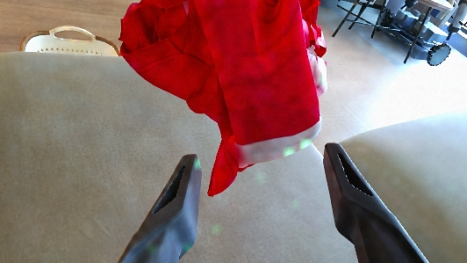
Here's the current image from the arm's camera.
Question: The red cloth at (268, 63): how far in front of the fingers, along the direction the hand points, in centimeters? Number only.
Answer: 2.2

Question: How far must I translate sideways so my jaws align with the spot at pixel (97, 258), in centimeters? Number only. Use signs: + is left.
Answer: +16.3

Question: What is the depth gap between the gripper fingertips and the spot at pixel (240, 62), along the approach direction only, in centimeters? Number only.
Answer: 2.3

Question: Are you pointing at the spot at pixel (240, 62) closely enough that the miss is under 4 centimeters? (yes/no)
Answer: yes

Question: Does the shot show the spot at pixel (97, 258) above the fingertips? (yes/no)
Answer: no

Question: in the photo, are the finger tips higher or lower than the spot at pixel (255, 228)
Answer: higher

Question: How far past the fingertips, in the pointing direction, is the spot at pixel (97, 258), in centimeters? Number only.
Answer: 7.9

